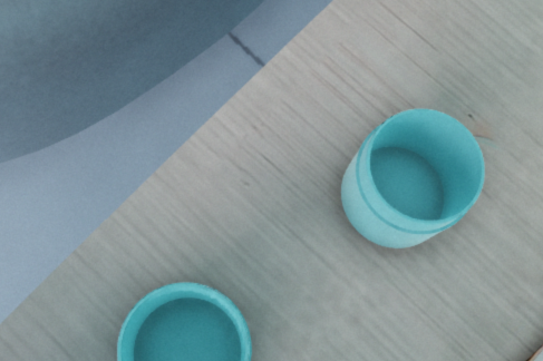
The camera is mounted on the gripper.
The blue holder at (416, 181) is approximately 67 millimeters in width.
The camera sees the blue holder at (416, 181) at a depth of 340 millimeters.
